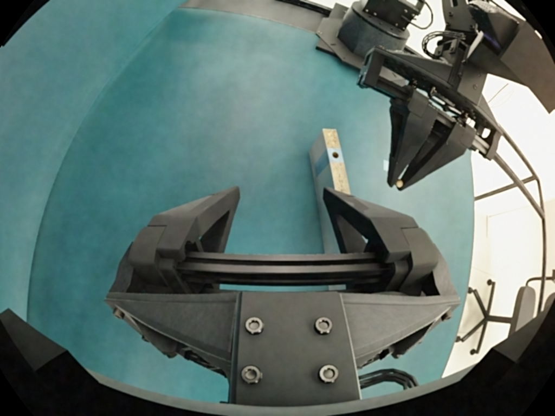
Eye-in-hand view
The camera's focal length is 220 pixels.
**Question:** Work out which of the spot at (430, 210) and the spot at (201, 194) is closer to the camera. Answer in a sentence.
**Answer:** Between the spot at (430, 210) and the spot at (201, 194), the one more in the foreground is the spot at (201, 194).

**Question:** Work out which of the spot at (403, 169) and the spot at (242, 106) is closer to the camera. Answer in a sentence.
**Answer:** Between the spot at (403, 169) and the spot at (242, 106), the one more in the foreground is the spot at (403, 169).

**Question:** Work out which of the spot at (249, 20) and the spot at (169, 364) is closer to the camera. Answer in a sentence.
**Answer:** Between the spot at (249, 20) and the spot at (169, 364), the one more in the foreground is the spot at (169, 364).

